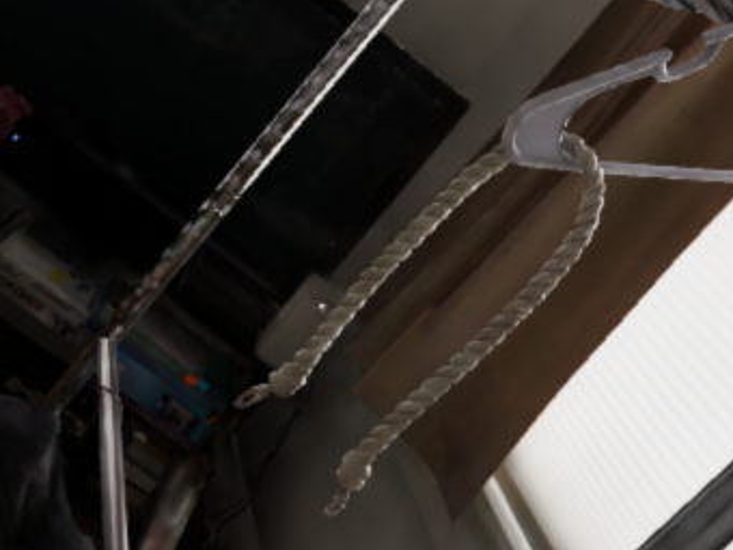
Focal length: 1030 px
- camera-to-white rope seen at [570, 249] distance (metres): 0.58
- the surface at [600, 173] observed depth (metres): 0.58
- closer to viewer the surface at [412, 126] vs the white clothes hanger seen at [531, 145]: white clothes hanger seen at [531, 145]
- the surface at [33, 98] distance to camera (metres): 2.16
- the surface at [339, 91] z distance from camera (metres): 2.14
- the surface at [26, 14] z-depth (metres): 2.12
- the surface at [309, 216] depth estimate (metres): 2.23
